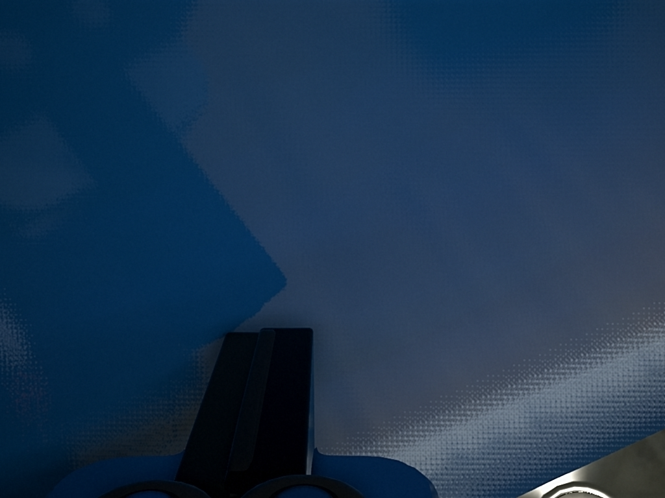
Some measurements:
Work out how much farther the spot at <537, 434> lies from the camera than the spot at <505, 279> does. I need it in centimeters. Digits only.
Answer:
6
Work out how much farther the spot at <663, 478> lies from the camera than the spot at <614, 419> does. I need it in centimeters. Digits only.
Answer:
75
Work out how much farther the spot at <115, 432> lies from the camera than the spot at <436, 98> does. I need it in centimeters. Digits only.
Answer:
2
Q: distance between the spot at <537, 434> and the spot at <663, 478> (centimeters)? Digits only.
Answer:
88
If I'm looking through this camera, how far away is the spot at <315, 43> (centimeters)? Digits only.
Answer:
7
